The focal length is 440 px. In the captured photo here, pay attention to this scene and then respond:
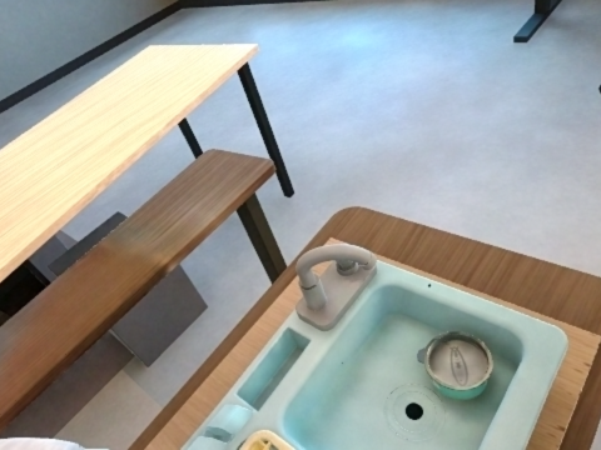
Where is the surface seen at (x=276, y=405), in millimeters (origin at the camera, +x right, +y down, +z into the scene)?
(-25, 184, 449)

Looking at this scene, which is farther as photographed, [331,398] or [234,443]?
[331,398]

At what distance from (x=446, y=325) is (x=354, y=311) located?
10.4 centimetres

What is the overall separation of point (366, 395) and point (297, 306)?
0.12m

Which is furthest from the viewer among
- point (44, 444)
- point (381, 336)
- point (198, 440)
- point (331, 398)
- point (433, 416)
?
point (381, 336)

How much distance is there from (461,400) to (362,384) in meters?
0.10

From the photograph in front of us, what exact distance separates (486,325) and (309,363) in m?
0.19

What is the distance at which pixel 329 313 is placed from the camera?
0.50m

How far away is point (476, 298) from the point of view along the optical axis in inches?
18.82

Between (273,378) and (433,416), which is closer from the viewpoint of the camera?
(433,416)

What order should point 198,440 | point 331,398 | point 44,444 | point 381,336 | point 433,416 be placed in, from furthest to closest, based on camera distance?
point 381,336 → point 331,398 → point 433,416 → point 198,440 → point 44,444

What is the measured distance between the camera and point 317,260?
1.489 feet

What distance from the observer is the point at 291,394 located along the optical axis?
45.5 cm

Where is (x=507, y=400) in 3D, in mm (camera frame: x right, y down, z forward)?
(183, 156, 395)

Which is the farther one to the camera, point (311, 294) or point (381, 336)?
point (381, 336)

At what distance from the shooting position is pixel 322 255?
17.74 inches

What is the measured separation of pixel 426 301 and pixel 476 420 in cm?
12.8

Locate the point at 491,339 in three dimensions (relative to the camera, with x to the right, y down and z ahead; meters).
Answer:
(0.201, 0.121, 0.470)

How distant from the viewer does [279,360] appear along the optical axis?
520 mm

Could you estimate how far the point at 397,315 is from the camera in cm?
54.9

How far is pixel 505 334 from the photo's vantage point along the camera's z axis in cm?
45.3

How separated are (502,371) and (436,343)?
72 millimetres

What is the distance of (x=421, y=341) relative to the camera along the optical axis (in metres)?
0.52
